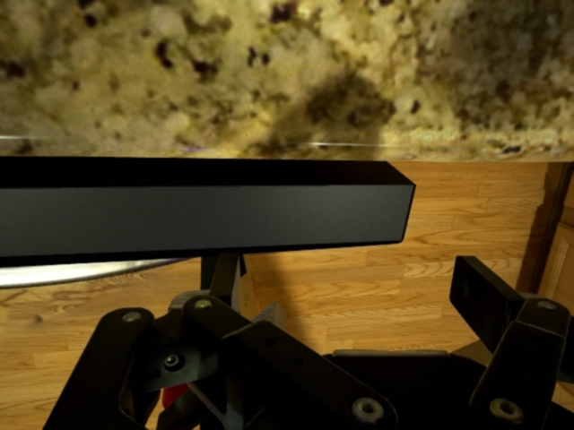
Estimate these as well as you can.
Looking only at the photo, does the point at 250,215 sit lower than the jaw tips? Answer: No.
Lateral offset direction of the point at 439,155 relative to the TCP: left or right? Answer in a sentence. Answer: To bring the tool in line with the point at 439,155, nudge it right.
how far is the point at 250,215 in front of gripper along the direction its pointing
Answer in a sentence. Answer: Only counting the approach direction, the point at 250,215 is forward of the fingertip plane by 0.077 meters.
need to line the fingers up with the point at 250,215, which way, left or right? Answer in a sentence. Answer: The lateral correction needed for the point at 250,215 is to the left.
